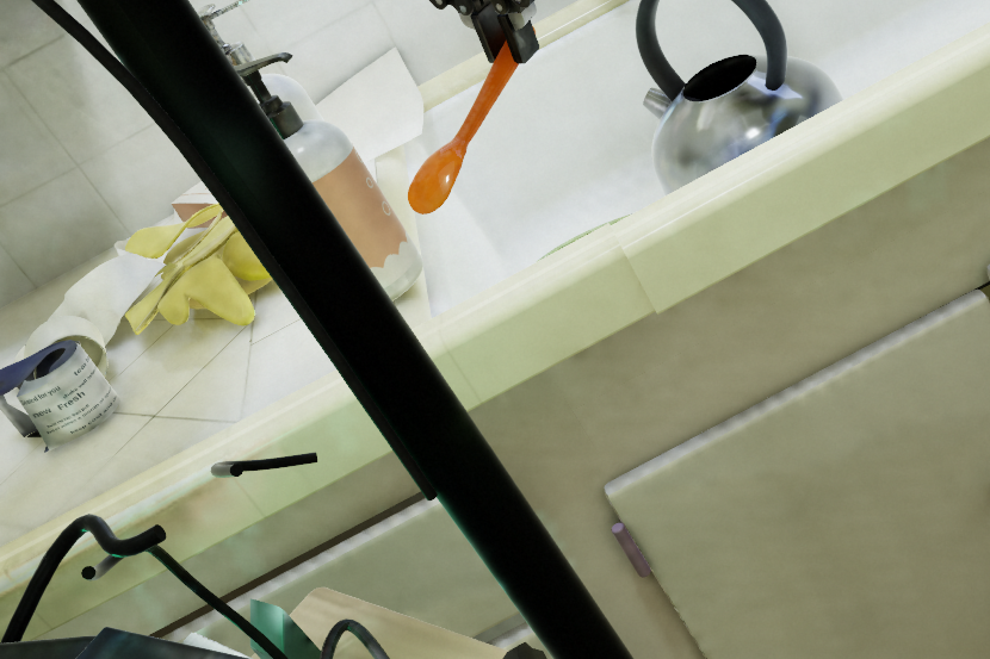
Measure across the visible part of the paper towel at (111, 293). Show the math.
Actual span ≈ 4.4 cm
Endpoints: (89, 272), (128, 308)
Apparent span = √((128 - 89)² + (308 - 272)²) = 53 px
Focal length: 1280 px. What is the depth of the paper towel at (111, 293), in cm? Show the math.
Depth = focal length × actual span / apparent span = 1280 × 4.4 / 53 = 106.3 cm
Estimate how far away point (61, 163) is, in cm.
124.8
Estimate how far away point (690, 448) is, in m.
0.860
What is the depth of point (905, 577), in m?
0.946
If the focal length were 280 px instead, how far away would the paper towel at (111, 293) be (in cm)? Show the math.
Depth = focal length × actual span / apparent span = 280 × 4.4 / 53 = 23.2 cm
